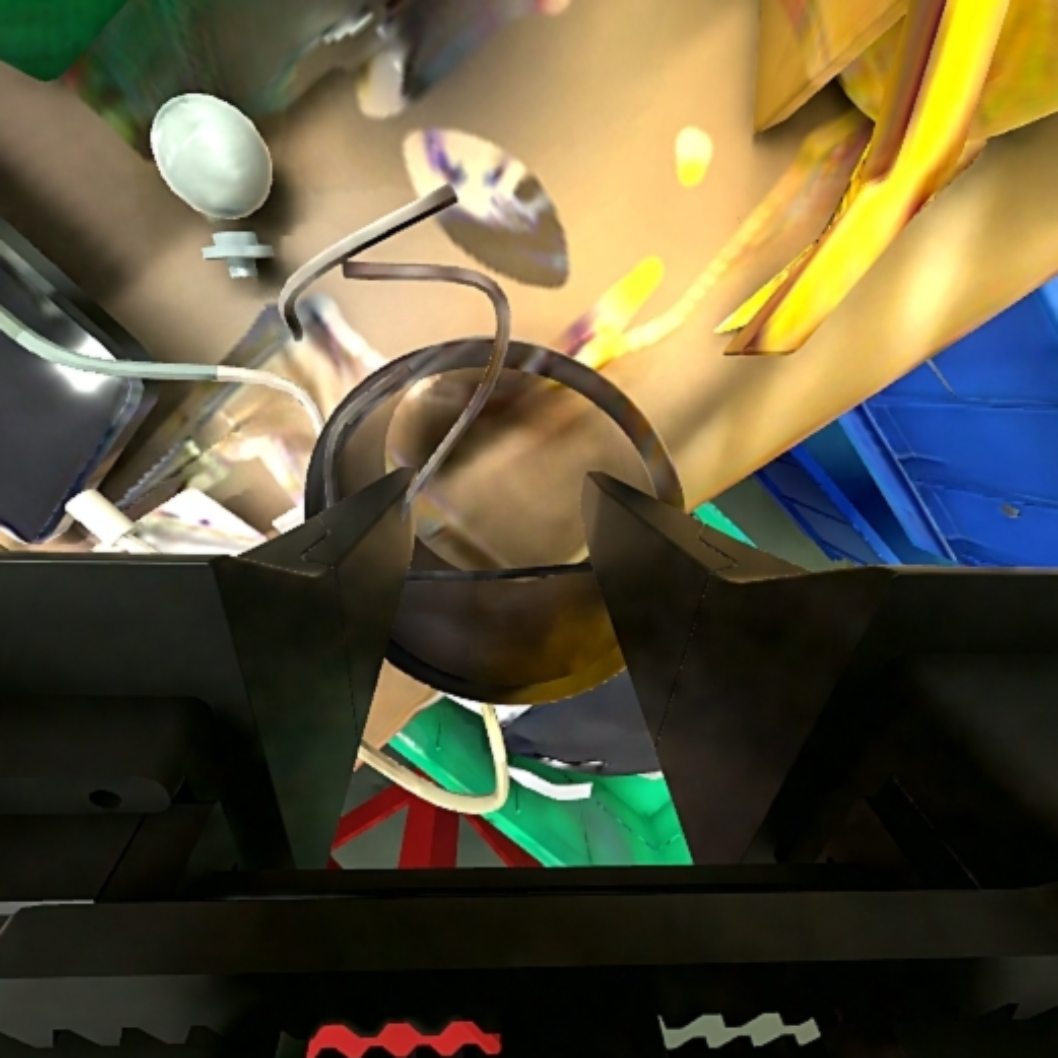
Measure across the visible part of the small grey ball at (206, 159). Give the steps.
True size ~ 2.5 cm
Edge pixels: (174, 192), (247, 120)
Size in pixels = sqrt((247 - 174)**2 + (192 - 120)**2) = 103 px
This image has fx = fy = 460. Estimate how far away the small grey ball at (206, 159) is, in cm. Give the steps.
Distance = focal length * true size / size in pixels = 460 * 2.5 / 103 = 11.2 cm
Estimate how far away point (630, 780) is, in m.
0.62
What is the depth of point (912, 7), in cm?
7.8
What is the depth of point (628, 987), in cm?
2.7
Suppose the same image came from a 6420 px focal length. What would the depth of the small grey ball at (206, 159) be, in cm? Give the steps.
Distance = focal length * true size / size in pixels = 6420 * 2.5 / 103 = 155.8 cm
